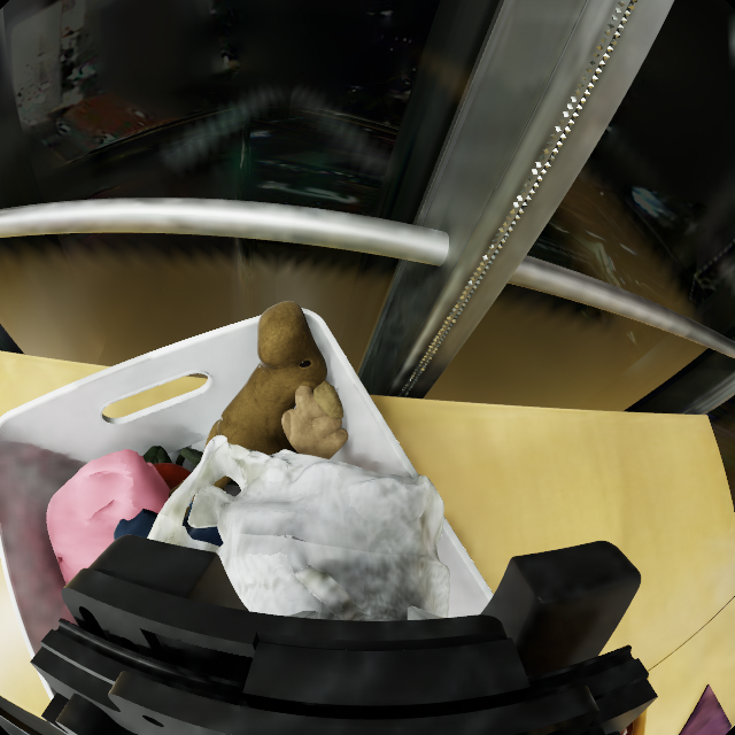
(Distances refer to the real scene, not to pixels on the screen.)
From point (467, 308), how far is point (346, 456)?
0.645 feet

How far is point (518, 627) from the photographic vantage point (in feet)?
0.125

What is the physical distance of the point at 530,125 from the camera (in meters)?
0.190

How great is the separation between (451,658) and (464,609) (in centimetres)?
23.9

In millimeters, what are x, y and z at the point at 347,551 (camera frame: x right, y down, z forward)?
(-9, 81, 141)

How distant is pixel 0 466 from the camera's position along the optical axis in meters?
0.150

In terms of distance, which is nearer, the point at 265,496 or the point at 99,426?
the point at 265,496

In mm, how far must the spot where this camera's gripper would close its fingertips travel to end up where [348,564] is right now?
25

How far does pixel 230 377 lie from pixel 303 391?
0.269ft

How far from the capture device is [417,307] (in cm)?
41.1

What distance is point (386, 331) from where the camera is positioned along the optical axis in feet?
1.808

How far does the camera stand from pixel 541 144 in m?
0.201

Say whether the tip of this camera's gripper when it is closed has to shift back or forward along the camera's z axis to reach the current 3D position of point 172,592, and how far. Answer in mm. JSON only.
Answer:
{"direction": "back", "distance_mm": 94}

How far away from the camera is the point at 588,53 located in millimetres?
133

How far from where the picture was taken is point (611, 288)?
1.233 ft

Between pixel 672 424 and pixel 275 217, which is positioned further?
pixel 672 424

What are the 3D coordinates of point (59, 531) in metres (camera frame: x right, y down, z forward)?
(-0.219, 0.116, 0.164)

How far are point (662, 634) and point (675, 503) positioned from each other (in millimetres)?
243

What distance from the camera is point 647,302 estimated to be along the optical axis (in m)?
0.394

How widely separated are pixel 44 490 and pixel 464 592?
0.347 m

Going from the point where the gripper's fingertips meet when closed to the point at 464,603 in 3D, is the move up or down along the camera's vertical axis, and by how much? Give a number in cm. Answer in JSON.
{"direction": "down", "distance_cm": 6.1}

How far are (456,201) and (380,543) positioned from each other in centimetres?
30.6

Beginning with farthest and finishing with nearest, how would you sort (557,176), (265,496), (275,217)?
1. (275,217)
2. (557,176)
3. (265,496)

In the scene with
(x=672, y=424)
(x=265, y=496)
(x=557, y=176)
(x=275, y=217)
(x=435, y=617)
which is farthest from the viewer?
(x=672, y=424)

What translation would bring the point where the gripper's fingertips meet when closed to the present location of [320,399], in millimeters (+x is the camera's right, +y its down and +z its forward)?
(-33, -84, 129)

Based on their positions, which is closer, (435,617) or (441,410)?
(435,617)

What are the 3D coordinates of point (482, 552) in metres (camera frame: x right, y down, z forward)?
(0.131, 0.211, 0.350)
